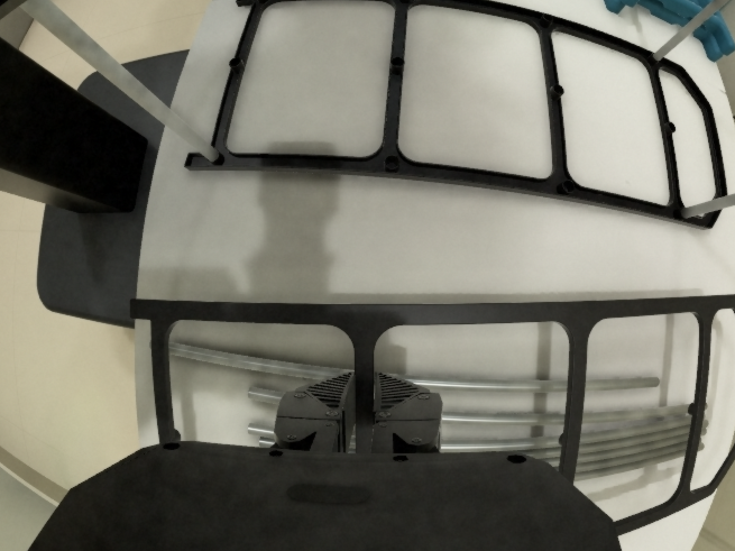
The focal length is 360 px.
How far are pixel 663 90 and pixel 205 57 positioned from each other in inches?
17.53

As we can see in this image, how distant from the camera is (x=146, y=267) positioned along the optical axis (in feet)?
0.806

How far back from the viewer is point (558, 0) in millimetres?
245

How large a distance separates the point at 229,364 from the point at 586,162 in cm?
31.1

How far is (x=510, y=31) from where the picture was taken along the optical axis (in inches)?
9.64

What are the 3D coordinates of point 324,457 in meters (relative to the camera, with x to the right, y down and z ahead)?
(-0.008, 0.035, 0.062)

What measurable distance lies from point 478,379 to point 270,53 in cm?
30.2

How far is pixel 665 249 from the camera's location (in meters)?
0.232

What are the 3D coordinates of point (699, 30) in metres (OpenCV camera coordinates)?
(0.408, -0.304, 0.224)

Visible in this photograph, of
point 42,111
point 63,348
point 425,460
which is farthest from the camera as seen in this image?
point 63,348

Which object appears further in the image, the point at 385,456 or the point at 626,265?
the point at 626,265

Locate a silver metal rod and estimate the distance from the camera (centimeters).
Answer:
[624,460], 21.6 centimeters

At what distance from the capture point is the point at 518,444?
222 millimetres

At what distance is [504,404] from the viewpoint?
0.232m

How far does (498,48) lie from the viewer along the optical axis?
24.4cm

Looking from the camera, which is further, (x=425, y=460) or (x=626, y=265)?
(x=626, y=265)

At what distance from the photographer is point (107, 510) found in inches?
1.33

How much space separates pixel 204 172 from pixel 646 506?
0.504m
